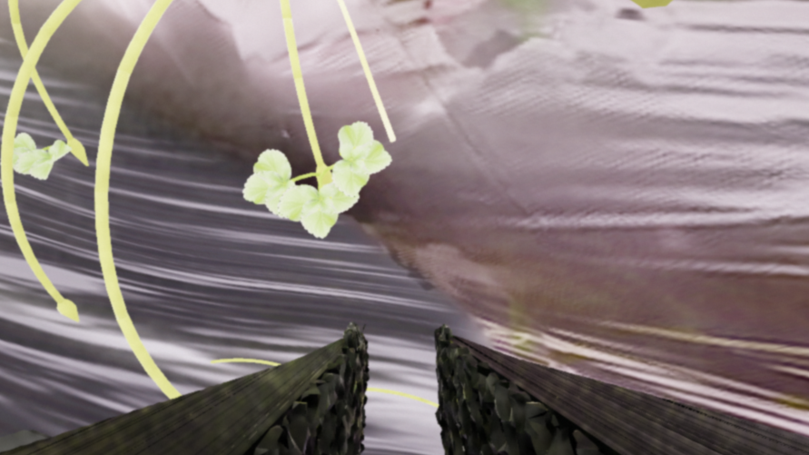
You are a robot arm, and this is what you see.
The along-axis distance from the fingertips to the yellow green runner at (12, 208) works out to 2.9in.
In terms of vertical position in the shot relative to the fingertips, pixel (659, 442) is further down.
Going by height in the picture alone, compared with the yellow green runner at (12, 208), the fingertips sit lower.
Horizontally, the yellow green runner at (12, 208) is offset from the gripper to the left.
